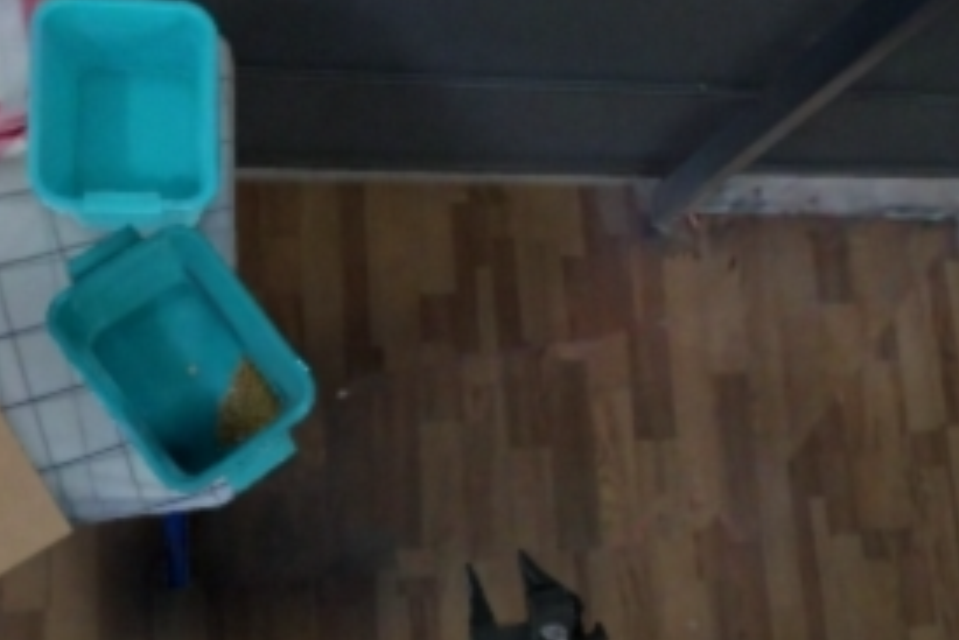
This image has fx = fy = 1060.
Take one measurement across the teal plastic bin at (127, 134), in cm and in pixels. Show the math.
Actual span ≈ 15.0 cm
Edges: (28, 111), (219, 111)
Span in pixels = 219 - 28 = 191 px
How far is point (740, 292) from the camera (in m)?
1.94
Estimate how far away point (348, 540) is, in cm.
169.6
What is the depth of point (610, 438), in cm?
183.0
